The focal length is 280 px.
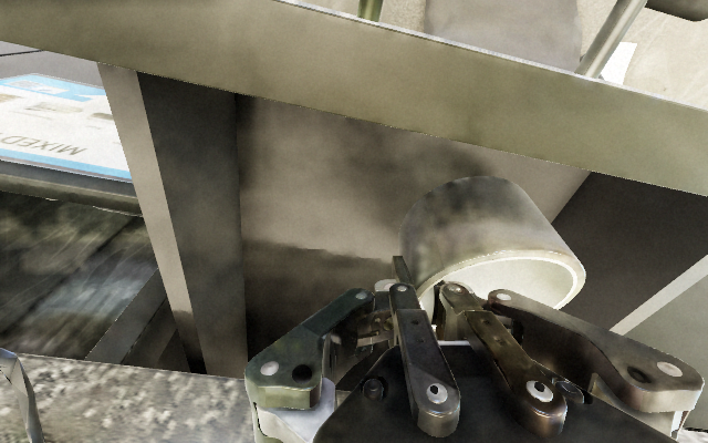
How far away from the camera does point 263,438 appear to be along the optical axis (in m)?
0.081

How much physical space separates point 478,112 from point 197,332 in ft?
0.649

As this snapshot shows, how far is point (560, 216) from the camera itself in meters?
0.218

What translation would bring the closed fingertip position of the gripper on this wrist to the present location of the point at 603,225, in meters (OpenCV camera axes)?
(0.130, -0.028, 0.014)

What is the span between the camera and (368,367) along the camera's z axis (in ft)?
1.215

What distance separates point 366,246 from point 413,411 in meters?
0.178

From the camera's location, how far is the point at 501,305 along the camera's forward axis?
4.45 inches

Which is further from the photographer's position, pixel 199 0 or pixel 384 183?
pixel 384 183

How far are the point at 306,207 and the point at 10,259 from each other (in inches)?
23.60

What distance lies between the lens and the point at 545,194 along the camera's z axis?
210 millimetres

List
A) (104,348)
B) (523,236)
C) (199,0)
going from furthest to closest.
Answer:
(104,348) → (523,236) → (199,0)

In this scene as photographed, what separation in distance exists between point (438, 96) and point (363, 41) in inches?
0.86

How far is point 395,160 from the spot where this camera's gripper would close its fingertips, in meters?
0.078

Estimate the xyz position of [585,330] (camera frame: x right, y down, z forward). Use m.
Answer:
(0.079, 0.037, 0.095)

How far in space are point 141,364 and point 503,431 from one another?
0.194 metres

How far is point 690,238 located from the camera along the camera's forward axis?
0.138m

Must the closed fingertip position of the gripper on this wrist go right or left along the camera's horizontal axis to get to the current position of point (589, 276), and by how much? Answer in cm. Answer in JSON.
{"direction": "right", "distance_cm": 12.4}

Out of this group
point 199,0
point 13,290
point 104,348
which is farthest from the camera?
point 13,290

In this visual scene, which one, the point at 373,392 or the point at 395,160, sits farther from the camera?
the point at 395,160

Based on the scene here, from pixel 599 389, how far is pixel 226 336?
25.2 cm

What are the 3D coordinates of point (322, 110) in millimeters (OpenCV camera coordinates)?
(-8, -28, 71)

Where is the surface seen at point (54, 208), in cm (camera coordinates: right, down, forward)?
(-55.0, -2.3, 51.5)

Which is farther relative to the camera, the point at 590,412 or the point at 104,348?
the point at 104,348

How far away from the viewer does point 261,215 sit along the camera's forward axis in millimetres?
227

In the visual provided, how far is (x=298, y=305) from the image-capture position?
0.295m

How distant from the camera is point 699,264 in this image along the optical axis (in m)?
0.135

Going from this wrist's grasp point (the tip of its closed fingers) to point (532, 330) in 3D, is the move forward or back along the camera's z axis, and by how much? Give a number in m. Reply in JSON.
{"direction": "back", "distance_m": 0.064}
